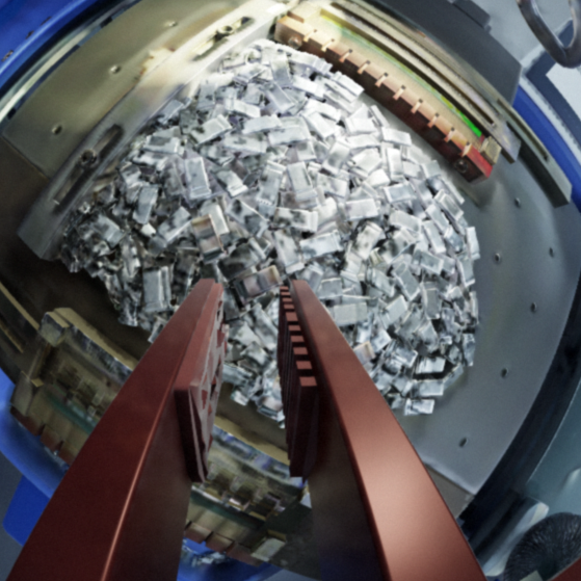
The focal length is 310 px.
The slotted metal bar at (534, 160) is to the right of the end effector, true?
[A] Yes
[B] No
A
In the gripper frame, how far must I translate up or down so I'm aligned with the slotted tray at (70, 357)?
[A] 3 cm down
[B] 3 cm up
A
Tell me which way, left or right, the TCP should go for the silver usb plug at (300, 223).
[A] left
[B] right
B
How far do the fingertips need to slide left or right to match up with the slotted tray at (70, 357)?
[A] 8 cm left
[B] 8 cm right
A
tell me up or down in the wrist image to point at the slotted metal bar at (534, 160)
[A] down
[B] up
B
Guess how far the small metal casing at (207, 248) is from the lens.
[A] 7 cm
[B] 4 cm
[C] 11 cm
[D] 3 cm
C
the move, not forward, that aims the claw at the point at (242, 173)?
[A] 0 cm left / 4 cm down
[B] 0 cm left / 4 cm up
B
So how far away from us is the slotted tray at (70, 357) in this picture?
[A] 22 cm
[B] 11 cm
B
